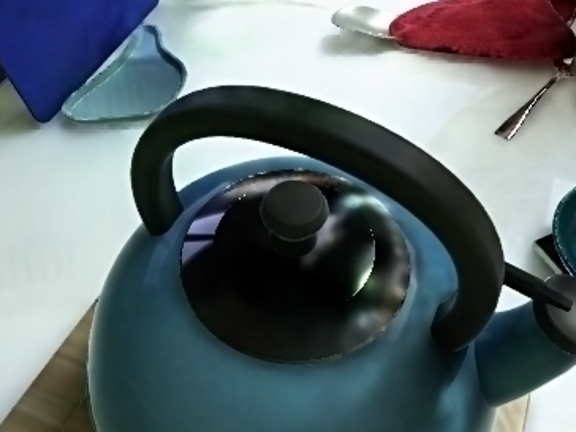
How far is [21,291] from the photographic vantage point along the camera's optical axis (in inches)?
18.88

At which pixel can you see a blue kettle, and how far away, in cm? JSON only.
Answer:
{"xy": [165, 391], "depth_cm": 27.1}

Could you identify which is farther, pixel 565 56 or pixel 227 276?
pixel 565 56

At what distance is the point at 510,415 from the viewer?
40.1 cm

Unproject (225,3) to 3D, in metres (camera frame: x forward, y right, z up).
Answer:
(0.717, -0.069, 0.234)

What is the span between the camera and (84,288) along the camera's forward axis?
48.0 cm

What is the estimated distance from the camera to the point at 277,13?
702 mm

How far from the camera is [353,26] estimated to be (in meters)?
0.647

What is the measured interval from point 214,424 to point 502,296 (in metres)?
0.274

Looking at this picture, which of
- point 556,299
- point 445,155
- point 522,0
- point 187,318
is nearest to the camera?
point 556,299

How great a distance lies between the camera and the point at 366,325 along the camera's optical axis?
0.268 metres

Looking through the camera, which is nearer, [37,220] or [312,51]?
[37,220]

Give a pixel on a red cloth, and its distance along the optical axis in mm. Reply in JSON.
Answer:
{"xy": [540, 18], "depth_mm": 633}

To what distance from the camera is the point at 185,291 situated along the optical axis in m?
0.282

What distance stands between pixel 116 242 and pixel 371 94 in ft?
0.884

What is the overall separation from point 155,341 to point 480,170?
35.3cm

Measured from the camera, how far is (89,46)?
2.067 feet

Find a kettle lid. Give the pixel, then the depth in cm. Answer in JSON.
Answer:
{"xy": [279, 239], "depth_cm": 27.6}

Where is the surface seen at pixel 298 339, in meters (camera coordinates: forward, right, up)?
(0.263, 0.004, -0.048)

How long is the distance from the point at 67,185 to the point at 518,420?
0.380 metres
